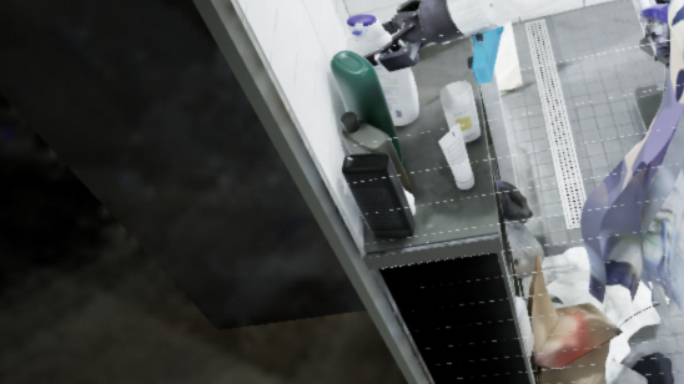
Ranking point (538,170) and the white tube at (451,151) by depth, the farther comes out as point (538,170).
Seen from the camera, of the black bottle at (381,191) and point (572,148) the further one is point (572,148).
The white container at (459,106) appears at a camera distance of 116 centimetres.
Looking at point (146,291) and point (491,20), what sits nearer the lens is point (491,20).
